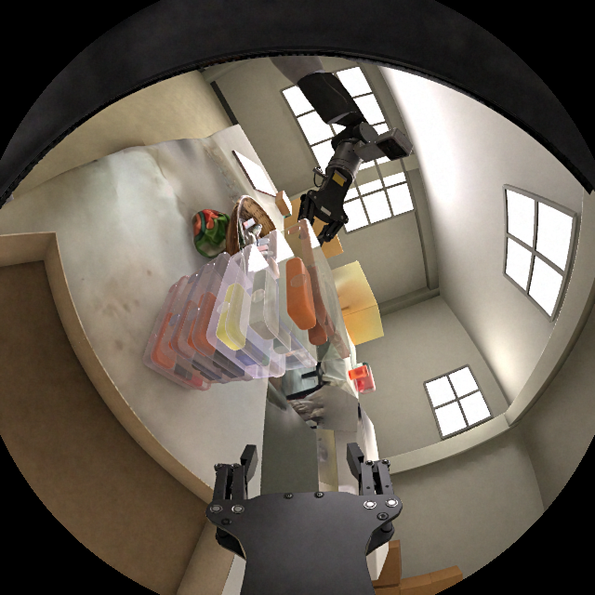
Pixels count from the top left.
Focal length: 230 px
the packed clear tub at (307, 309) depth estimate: 18 centimeters
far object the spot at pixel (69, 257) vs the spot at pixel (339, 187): the spot at pixel (339, 187)
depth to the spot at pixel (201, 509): 20 centimeters
